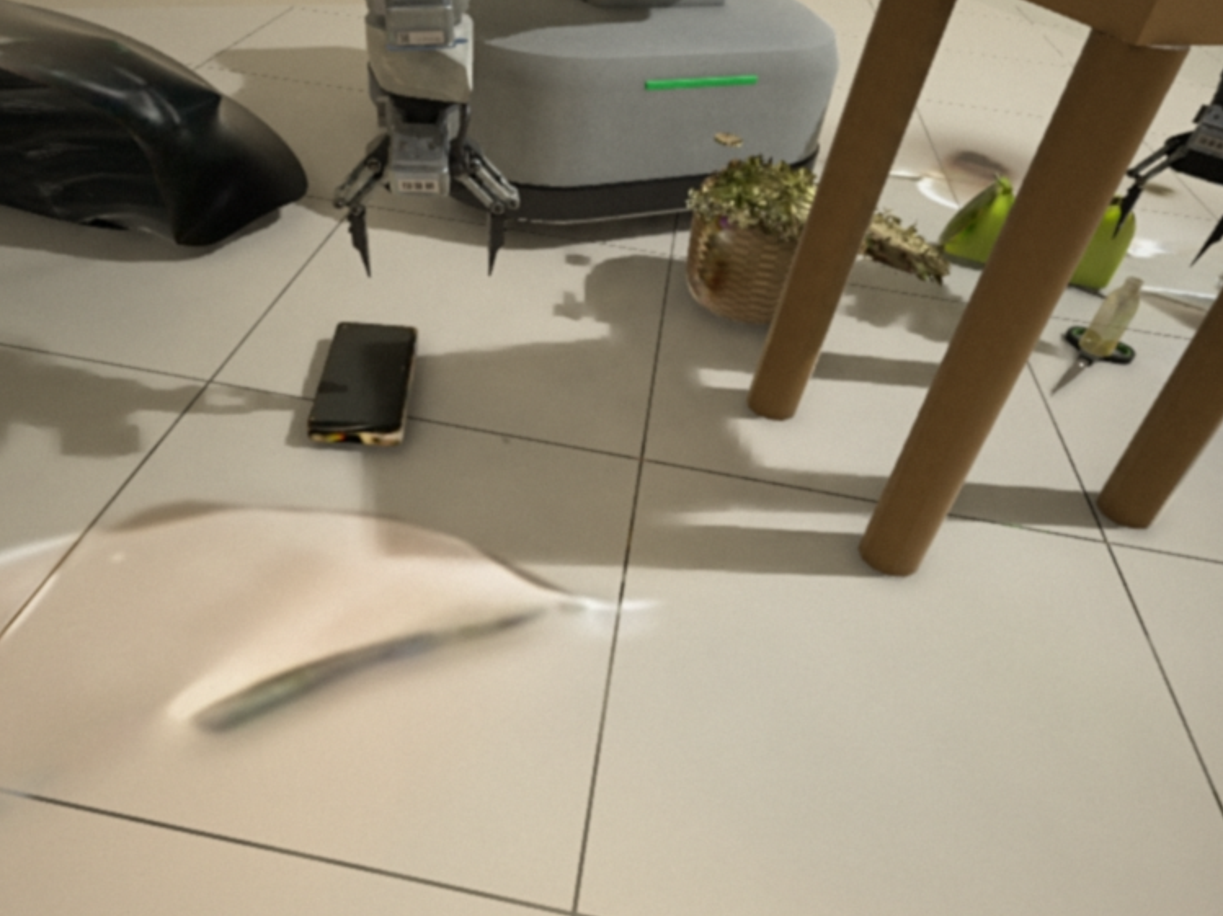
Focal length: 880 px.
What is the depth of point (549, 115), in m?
1.023
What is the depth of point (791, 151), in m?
1.190
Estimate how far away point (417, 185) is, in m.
0.623
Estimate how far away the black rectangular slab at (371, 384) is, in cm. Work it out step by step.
Actual size: about 8.8 cm
Edge pixels: (321, 376), (409, 391)
Size in pixels = sqrt((409 - 321)^2 + (391 - 376)^2) = 89 px
Depth = focal length * actual size / size in pixels = 880 * 8.8 / 89 = 87.0 cm
